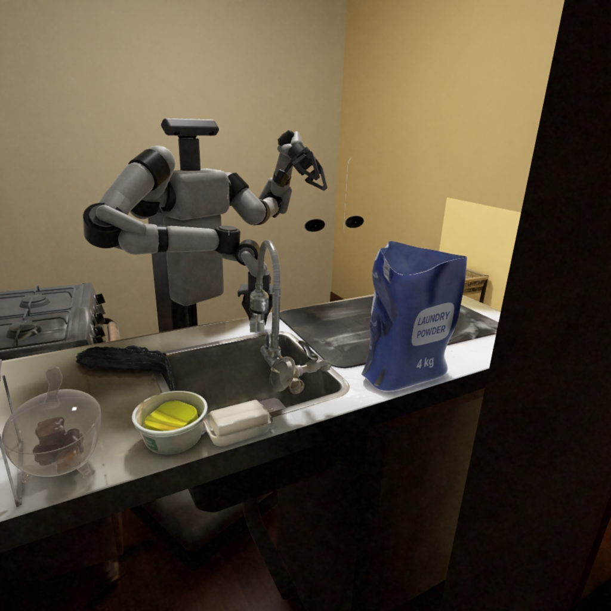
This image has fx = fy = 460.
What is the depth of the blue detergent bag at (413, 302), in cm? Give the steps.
Physical size ≈ 32.1 cm
Edge pixels: (397, 390), (424, 248)
Size in the image = √((424 − 397)² + (390 − 248)²) = 145 px
Depth = focal length × physical size / size in the image = 460 × 32.1 / 145 = 101.8 cm
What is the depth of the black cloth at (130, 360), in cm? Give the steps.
Physical size ≈ 21.6 cm
Edge pixels: (87, 348), (171, 372)
Size in the image = √((171 − 87)² + (372 − 348)²) = 87 px
Depth = focal length × physical size / size in the image = 460 × 21.6 / 87 = 114.2 cm
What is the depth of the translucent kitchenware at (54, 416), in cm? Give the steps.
Physical size ≈ 12.1 cm
Edge pixels: (25, 453), (76, 390)
Size in the image = √((76 − 25)² + (453 − 390)²) = 81 px
Depth = focal length × physical size / size in the image = 460 × 12.1 / 81 = 68.7 cm
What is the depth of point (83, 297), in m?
1.555
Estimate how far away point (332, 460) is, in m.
1.067
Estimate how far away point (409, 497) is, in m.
1.313
